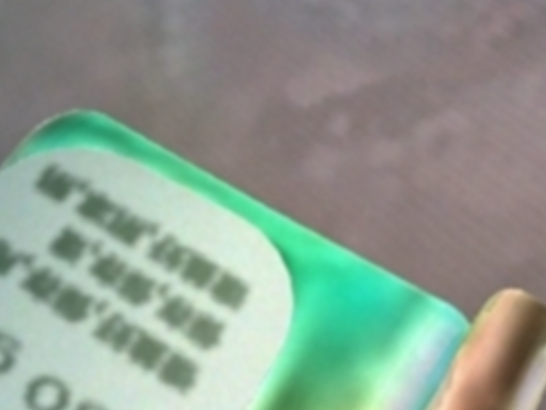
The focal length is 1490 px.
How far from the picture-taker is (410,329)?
16.7 cm

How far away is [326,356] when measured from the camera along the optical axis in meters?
0.165

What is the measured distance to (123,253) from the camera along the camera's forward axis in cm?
17.1

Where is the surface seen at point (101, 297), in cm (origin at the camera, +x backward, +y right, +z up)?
(-16.9, -1.9, -1.0)

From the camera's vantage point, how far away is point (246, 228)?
0.173m

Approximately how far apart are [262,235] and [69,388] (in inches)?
1.12

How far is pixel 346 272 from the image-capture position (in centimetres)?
17.3

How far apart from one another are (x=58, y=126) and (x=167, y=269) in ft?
0.081

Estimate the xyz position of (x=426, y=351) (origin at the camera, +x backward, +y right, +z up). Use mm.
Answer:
(-166, 17, -16)

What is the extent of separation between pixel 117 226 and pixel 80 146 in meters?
0.013

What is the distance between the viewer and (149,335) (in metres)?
0.166

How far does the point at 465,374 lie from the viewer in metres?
0.166

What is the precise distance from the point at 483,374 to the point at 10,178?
0.060m

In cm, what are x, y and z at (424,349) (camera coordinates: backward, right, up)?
(-16.6, 1.7, -1.6)

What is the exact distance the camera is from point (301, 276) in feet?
0.559

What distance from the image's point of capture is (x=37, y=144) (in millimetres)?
180
